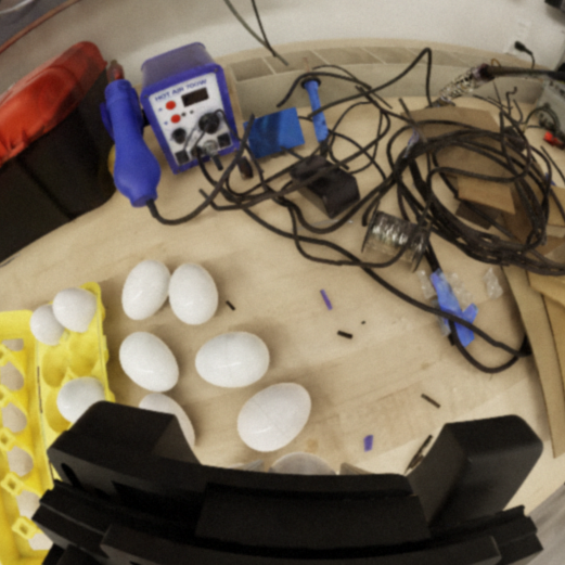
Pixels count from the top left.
The direct distance between the blue hot air gun at (137, 187) and the yellow egg crate at (88, 358) works out to 7.4in.
The range from the camera to the white egg at (159, 361) is 8.8in.
The blue hot air gun at (137, 187) lies at roughly 11.1in from the camera.
The surface at (287, 192) and the white egg at (159, 361) are 7.0in apart.
Going straight from the surface at (441, 113) to the surface at (261, 177) covers 12.3in.
Measured point to point, the surface at (7, 442) and the surface at (509, 132) are 32.5in apart.
The z-distance from the camera to the surface at (387, 318) is 10.2in.
